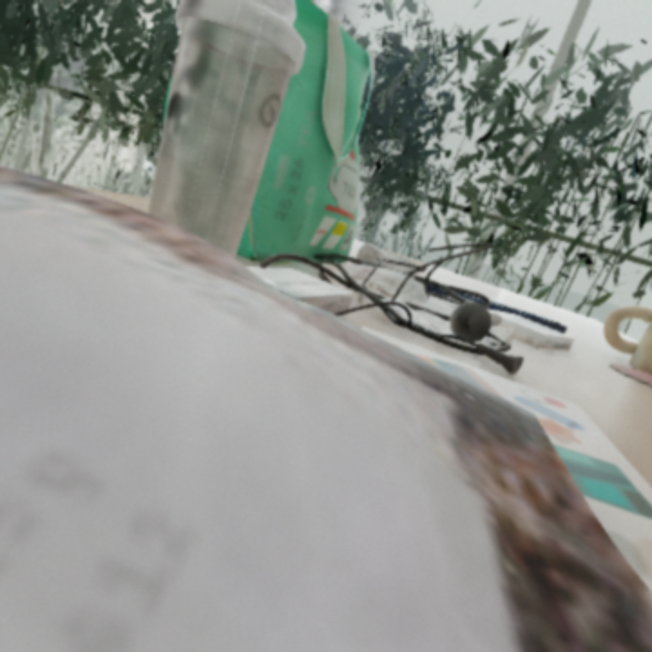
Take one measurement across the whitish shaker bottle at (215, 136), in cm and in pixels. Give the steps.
Real span ≈ 7.7 cm
Edge pixels: (163, 121), (267, 152)
Span in the image = √((267 - 163)² + (152 - 121)²) = 109 px
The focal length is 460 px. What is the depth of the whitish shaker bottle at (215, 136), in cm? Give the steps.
Distance from the camera = focal length × real span / span in the image = 460 × 7.7 / 109 = 32.5 cm
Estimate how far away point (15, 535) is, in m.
0.060
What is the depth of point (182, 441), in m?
0.085
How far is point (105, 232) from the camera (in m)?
0.140
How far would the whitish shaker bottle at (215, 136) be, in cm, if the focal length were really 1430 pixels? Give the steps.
Distance from the camera = focal length × real span / span in the image = 1430 × 7.7 / 109 = 101.0 cm
